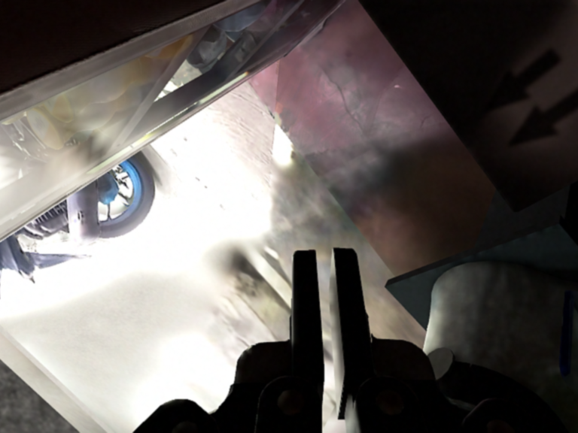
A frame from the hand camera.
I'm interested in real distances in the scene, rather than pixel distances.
* **Distance (point [544, 216], point [348, 249]):** 45.0 cm.
* **point [353, 294] → point [433, 52] length:** 23.0 cm.
* **closest between point [515, 277] and point [433, 52]:** Point [433, 52].
* **point [545, 2] camera distance:** 22.3 cm.
* **point [544, 216] distance from viewpoint:** 47.2 cm.
* **distance from camera to point [353, 294]:** 9.9 cm.
